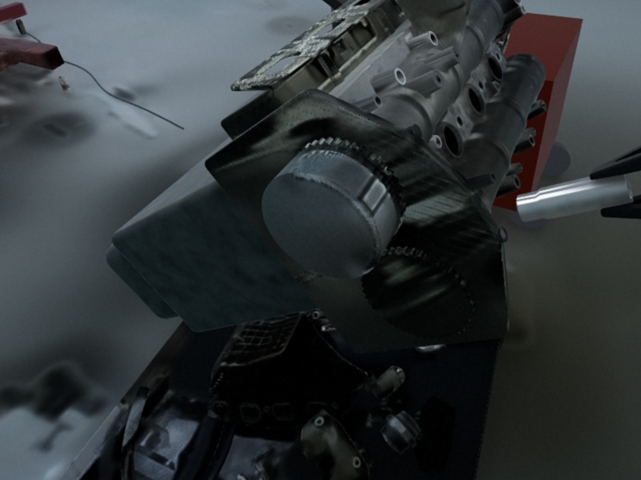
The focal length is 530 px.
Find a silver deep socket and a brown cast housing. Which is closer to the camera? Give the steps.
Silver deep socket: at (605, 188), depth ≈ 30.5 cm
Brown cast housing: at (323, 454), depth ≈ 88.2 cm
Comparison: 30.5 < 88.2
Closer to the camera: silver deep socket
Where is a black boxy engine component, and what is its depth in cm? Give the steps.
Pixel: (285, 365)
Opposite edges: (215, 363), (366, 378)
Apparent size = √((366 − 215)² + (378 − 363)²) = 152 px
Actual size ≈ 29.5 cm
Depth = focal length × actual size / apparent size = 530 × 29.5 / 152 = 102.9 cm
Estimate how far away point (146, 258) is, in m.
0.594
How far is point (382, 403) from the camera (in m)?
1.025
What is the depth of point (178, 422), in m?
1.006
